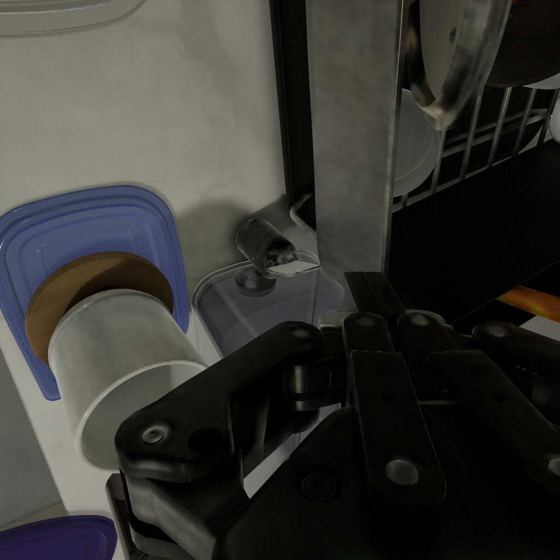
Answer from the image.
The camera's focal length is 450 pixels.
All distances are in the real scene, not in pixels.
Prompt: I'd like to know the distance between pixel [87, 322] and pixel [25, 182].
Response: 8.7 centimeters

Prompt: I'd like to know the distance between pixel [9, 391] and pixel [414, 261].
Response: 58.3 centimeters

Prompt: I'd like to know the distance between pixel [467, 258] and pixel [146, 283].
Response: 21.8 centimeters

